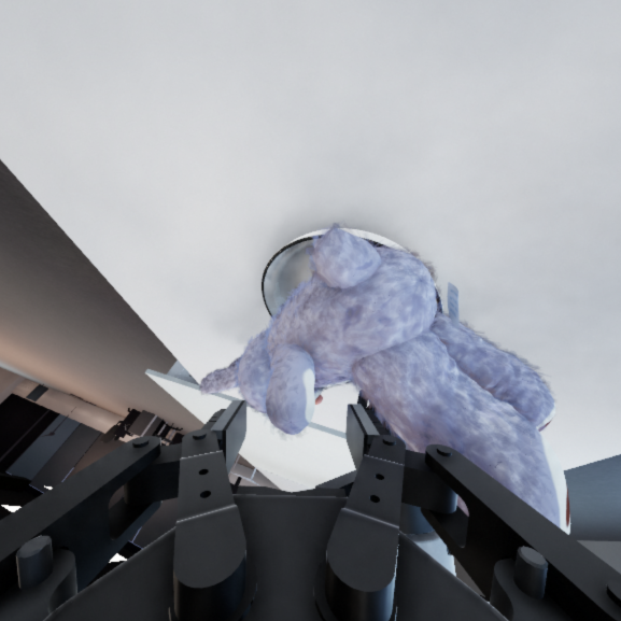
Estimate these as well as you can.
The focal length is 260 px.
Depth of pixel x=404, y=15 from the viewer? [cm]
about 14.6 centimeters
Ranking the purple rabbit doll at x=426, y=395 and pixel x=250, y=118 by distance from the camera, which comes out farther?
pixel x=250, y=118
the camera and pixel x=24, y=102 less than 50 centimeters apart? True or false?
true
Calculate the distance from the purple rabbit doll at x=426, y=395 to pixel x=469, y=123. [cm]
about 16.0 centimeters
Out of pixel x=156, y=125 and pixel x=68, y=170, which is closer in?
pixel x=156, y=125
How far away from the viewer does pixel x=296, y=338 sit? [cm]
about 18.2 centimeters
